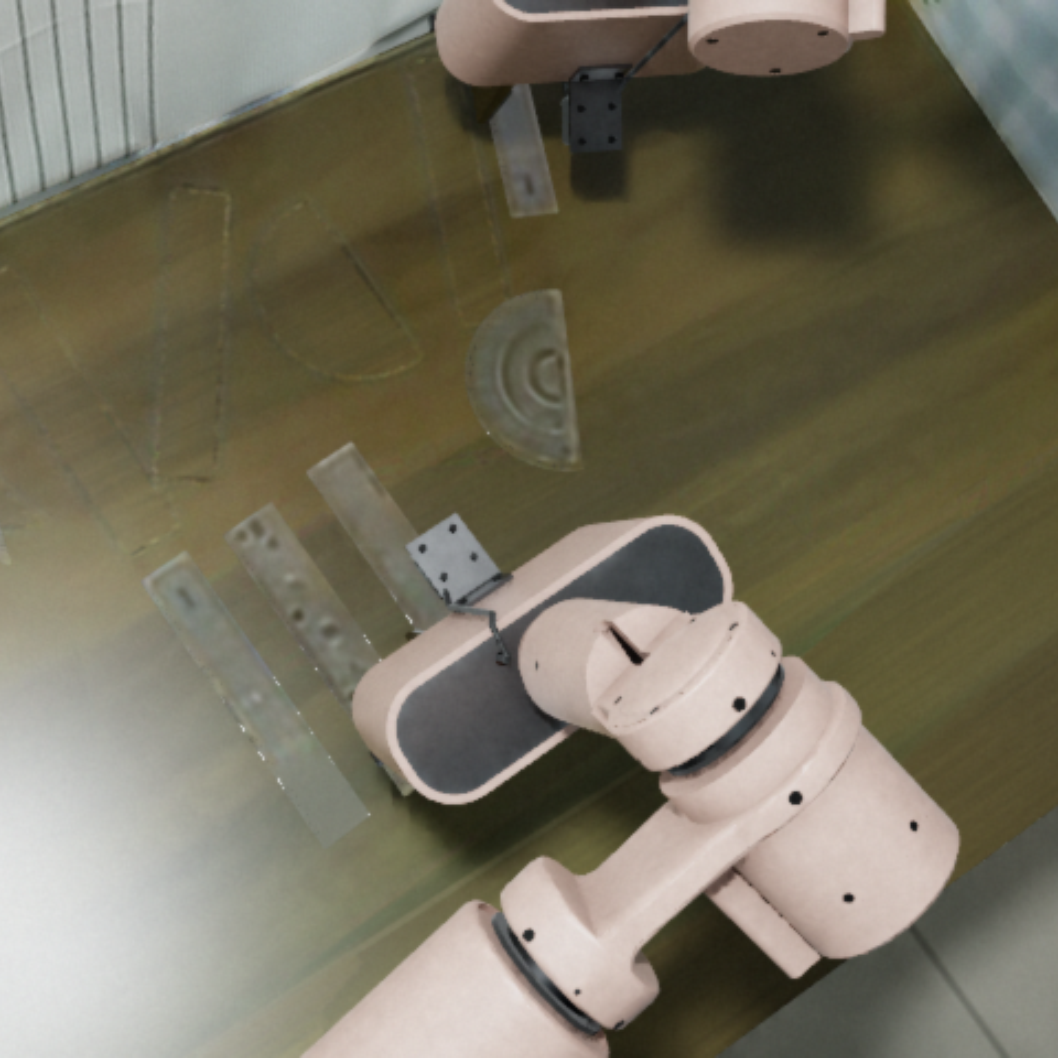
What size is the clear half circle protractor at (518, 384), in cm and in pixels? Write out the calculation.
Physical span ~ 9.4 cm
Edges: (508, 300), (529, 464)
Span in the image = sqrt((529 - 508)**2 + (464 - 300)**2) = 165 px
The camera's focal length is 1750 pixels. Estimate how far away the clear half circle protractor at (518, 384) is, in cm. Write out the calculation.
Distance = focal length * physical span / span in the image = 1750 * 9.4 / 165 = 99.7 cm
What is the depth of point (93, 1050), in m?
0.80
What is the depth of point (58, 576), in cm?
85.3
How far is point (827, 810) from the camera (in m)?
0.52
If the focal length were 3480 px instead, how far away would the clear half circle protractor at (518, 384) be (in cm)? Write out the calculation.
Distance = focal length * physical span / span in the image = 3480 * 9.4 / 165 = 198.3 cm
